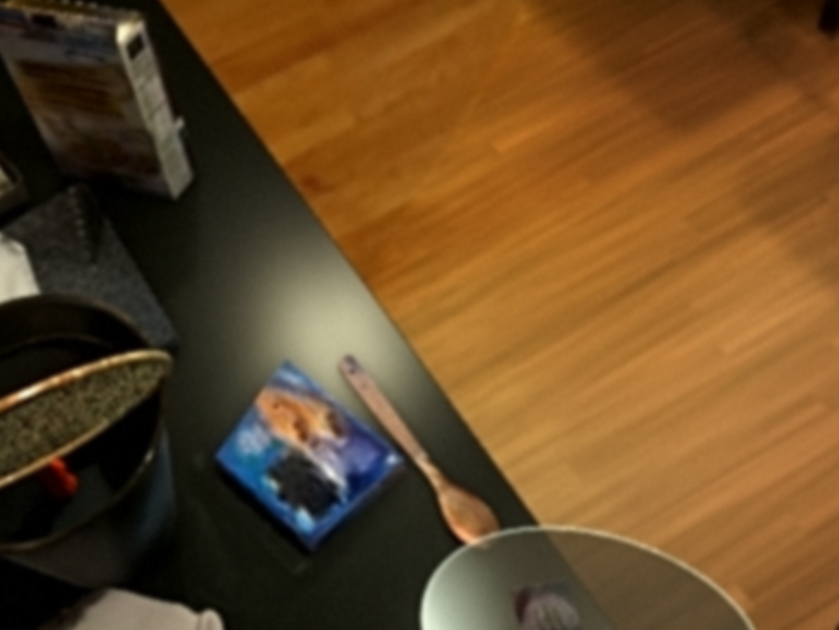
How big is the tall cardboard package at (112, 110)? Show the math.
Actual size ≈ 29.7 cm
Edges: (56, 0), (156, 196)
Size in pixels = √((156 − 56)² + (196 − 0)²) = 220 px
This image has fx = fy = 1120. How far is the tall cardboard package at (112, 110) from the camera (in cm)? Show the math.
Depth = focal length × actual size ÷ size in pixels = 1120 × 29.7 ÷ 220 = 151.2 cm
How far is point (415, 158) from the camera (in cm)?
250.4
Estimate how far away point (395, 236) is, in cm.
240.7
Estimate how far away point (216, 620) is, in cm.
123.0
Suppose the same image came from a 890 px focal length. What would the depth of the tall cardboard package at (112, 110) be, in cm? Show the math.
Depth = focal length × actual size ÷ size in pixels = 890 × 29.7 ÷ 220 = 120.2 cm
